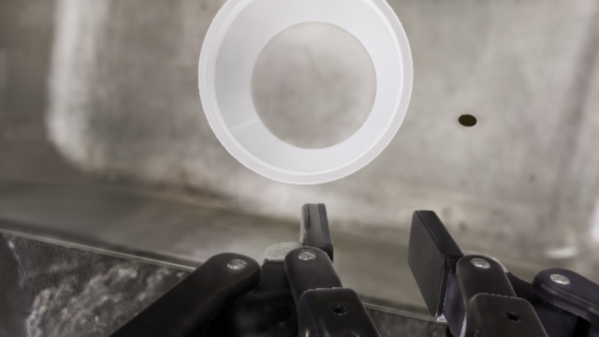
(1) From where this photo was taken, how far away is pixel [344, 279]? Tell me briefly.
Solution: 22.0 cm from the camera.
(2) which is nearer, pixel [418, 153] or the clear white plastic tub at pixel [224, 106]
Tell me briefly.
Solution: Going with the clear white plastic tub at pixel [224, 106].
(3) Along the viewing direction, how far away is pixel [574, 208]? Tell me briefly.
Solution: Roughly 31.2 cm.
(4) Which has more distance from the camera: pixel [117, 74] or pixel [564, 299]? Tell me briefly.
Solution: The farther one is pixel [117, 74].
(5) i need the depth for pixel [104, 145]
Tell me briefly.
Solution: I'd estimate 34.1 cm.
